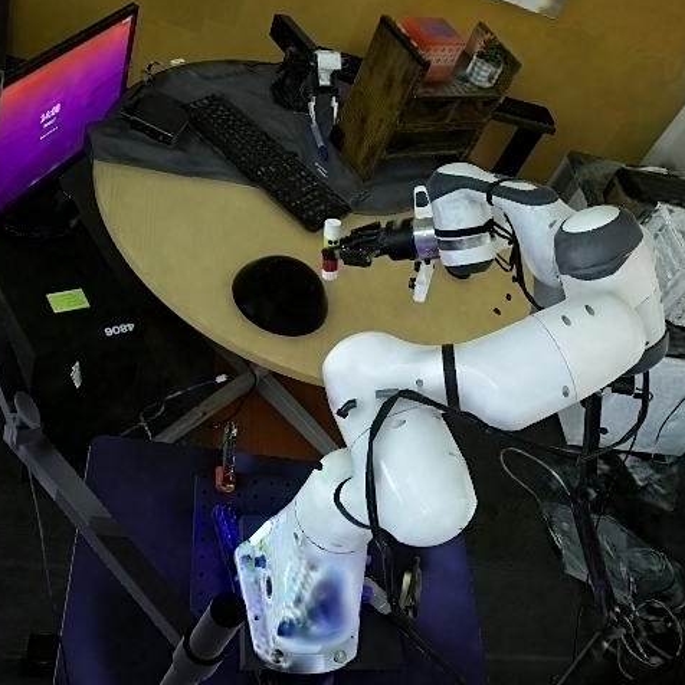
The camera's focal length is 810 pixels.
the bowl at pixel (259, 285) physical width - 0.19 m
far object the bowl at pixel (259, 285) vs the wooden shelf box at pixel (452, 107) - the wooden shelf box
